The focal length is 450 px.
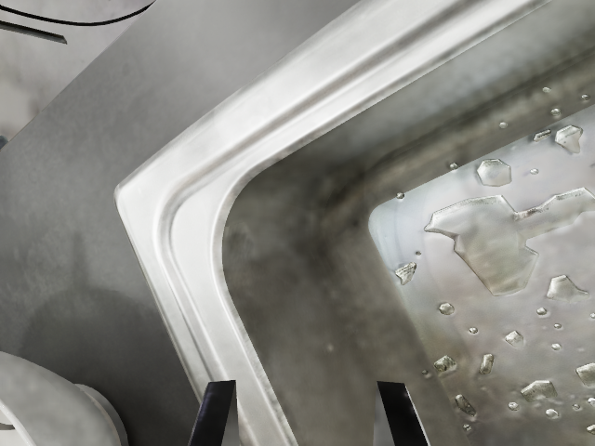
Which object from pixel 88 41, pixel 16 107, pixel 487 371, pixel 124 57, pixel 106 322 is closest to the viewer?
pixel 124 57

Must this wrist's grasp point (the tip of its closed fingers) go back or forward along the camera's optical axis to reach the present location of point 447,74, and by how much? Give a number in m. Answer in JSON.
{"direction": "forward", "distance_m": 0.065}

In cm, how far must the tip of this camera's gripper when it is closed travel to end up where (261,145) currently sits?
11.3

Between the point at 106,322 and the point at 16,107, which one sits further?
the point at 16,107

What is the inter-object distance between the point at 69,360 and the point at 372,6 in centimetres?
25.7

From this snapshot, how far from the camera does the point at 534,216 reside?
0.855 feet

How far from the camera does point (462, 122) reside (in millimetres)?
258

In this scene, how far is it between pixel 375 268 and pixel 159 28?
19.2 centimetres

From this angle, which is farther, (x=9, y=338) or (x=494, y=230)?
(x=9, y=338)

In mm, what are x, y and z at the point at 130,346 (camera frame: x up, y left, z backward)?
(-68, 92, -250)

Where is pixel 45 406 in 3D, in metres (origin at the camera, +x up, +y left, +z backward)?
(-0.077, 0.106, -0.191)

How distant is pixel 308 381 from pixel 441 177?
143 mm

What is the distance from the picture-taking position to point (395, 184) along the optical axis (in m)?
0.29

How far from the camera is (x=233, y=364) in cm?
21.7

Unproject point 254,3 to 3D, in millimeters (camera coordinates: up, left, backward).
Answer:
(89, 18, -184)

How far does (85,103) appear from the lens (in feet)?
0.77

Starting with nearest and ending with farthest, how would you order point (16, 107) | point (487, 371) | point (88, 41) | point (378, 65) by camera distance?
point (378, 65) → point (487, 371) → point (88, 41) → point (16, 107)

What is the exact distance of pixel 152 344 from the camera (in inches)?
9.53

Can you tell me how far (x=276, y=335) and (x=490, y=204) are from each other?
0.15m

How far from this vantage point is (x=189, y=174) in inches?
8.15

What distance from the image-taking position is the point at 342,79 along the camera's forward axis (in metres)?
0.17

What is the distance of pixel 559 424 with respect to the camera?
27.6 cm

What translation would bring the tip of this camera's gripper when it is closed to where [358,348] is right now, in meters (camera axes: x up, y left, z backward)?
(-0.034, -0.037, -0.180)

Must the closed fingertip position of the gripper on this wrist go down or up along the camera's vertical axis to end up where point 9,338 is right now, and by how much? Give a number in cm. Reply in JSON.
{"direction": "down", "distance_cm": 3.0}

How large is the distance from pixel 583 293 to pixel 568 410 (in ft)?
0.24

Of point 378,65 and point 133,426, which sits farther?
point 133,426

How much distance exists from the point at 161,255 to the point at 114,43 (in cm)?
10.5
